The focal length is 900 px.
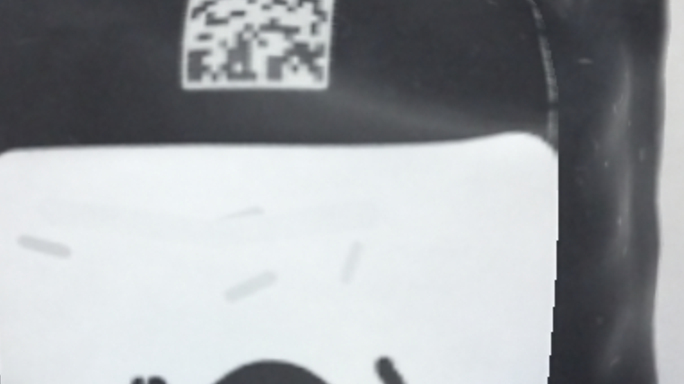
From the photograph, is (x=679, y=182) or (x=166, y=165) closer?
(x=166, y=165)

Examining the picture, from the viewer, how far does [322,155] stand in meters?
0.080

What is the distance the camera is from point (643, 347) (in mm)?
96

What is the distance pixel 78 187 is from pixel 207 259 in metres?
0.014

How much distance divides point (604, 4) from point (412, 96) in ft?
0.084

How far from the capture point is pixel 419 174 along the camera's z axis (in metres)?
0.079

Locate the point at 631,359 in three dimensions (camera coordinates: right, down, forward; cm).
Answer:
(3.1, 1.8, 9.4)

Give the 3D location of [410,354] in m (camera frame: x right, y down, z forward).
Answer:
(0.006, 0.015, 0.083)

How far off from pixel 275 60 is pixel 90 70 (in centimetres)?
1.7

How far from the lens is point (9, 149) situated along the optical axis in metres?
0.085

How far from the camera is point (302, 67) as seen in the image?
80mm

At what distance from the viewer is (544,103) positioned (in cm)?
7.8

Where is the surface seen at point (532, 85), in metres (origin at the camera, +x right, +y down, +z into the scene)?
(0.017, -0.009, 0.079)

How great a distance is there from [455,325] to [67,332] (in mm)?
38

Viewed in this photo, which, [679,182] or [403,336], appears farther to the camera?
[679,182]

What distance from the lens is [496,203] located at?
7.8 centimetres

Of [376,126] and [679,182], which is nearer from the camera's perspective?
[376,126]

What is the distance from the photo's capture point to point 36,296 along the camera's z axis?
8.8 cm

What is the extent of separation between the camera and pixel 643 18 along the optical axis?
0.094 m

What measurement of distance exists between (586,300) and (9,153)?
0.184ft
